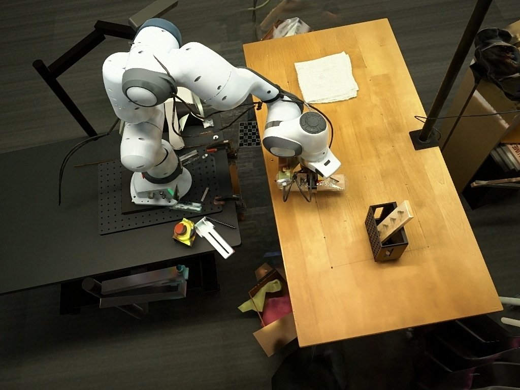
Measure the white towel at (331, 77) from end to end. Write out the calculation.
Physical size ≈ 20.5 cm
Endpoints: (299, 86), (351, 73)
Apparent size = sqrt((351 - 299)^2 + (86 - 73)^2) = 54 px
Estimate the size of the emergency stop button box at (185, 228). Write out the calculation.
Physical size ≈ 8.1 cm
Endpoints: (182, 242), (188, 220)
Apparent size = sqrt((188 - 182)^2 + (242 - 220)^2) = 23 px
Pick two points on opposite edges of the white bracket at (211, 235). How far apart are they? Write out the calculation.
Physical size ≈ 16.8 cm
Endpoints: (198, 221), (230, 256)
Apparent size = sqrt((230 - 198)^2 + (256 - 221)^2) = 47 px
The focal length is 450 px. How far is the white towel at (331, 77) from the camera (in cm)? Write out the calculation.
Depth = focal length * physical size / apparent size = 450 * 20.5 / 54 = 170.8 cm
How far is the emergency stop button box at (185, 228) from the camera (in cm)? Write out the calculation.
Depth = focal length * physical size / apparent size = 450 * 8.1 / 23 = 158.5 cm
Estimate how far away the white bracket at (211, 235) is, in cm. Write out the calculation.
Depth = focal length * physical size / apparent size = 450 * 16.8 / 47 = 160.9 cm
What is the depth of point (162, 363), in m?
2.147
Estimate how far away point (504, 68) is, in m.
1.613
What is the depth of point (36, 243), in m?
1.625
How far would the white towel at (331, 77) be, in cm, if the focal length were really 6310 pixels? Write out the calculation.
Depth = focal length * physical size / apparent size = 6310 * 20.5 / 54 = 2395.5 cm
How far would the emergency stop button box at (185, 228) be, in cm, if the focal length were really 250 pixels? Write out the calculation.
Depth = focal length * physical size / apparent size = 250 * 8.1 / 23 = 88.0 cm
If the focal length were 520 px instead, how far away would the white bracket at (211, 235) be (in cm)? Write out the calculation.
Depth = focal length * physical size / apparent size = 520 * 16.8 / 47 = 185.9 cm
